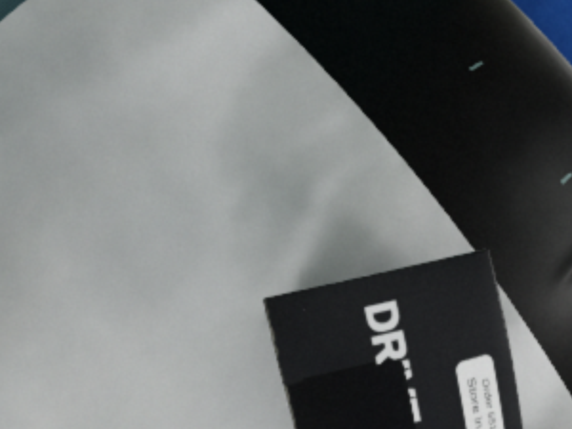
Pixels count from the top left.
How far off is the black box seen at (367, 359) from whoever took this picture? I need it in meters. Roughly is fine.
0.08 meters

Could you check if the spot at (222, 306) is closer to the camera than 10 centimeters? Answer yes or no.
No

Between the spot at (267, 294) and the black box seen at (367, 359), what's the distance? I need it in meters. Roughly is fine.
0.06 meters

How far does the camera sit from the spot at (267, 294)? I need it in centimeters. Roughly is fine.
14 centimeters

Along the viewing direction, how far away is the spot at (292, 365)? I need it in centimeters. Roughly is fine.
8 centimeters

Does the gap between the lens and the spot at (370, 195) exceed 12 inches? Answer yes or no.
No

